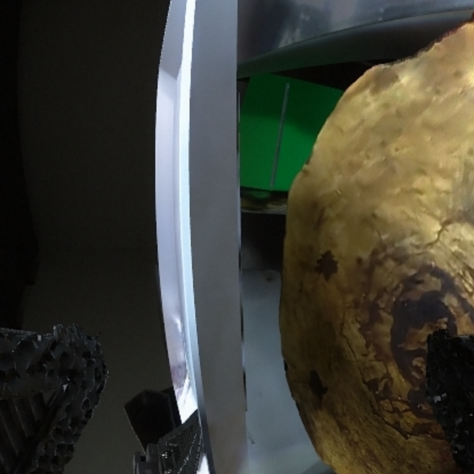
Query: how much distance between gripper fingers and point [374, 225]
Answer in inches. Answer in JSON.
Result: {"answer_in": 12.0}
Query: Sideways move to line up with point [340, 400], please. Answer in inches. Answer in JSON. Positive means right.
Result: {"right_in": 4.3}
Query: Tell me whether point [158, 161] is above or below the gripper axis in the wrist view, and how far. Answer in inches. Answer in JSON. Count up as positive.
Result: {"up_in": 3.7}
